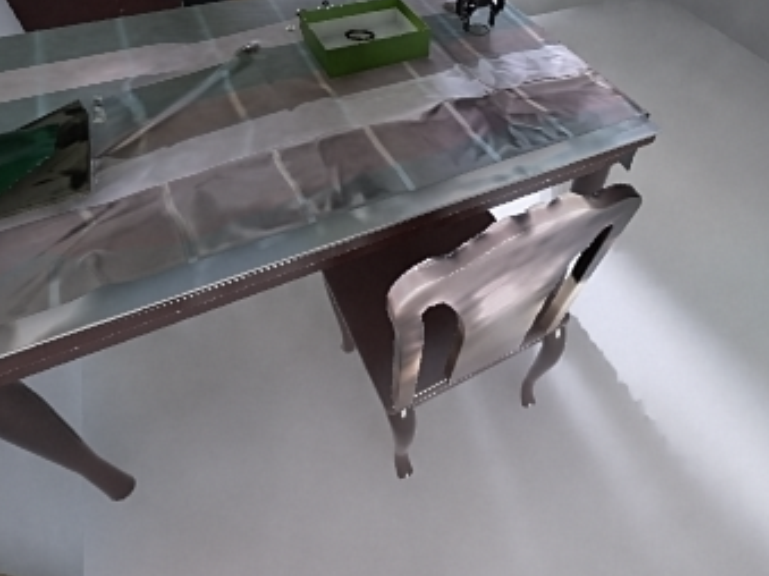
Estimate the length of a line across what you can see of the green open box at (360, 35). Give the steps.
True size ≈ 30.6 cm
Edges: (308, 46), (425, 23)
Apparent size = √((425 − 308)² + (46 − 23)²) = 119 px
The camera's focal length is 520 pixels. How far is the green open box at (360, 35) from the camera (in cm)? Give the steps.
Depth = focal length × true size ÷ apparent size = 520 × 30.6 ÷ 119 = 133.7 cm
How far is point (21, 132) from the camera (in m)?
1.00
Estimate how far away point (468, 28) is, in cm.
143.5
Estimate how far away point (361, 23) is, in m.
1.43
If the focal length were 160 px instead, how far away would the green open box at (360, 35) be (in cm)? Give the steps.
Depth = focal length × true size ÷ apparent size = 160 × 30.6 ÷ 119 = 41.1 cm
